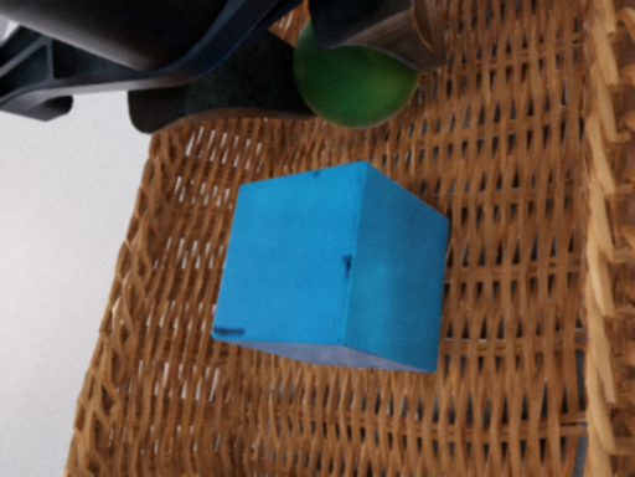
From where the picture was taken, the blue block seen at [360, 296] is about 15cm away.
The segment joining the brown wicker basket seen at [593, 180] and the blue block seen at [360, 296] has a length of 6cm.
Of the two, the surface at [146, 66] and the surface at [114, 460], the one nearest the camera is the surface at [146, 66].
In this photo, of the surface at [56, 367] and the brown wicker basket seen at [593, 180], the more distant one is the surface at [56, 367].
The surface at [213, 221] has a depth from the camera of 25cm.
Along the camera's viewing axis, the surface at [481, 133] is 20cm out.
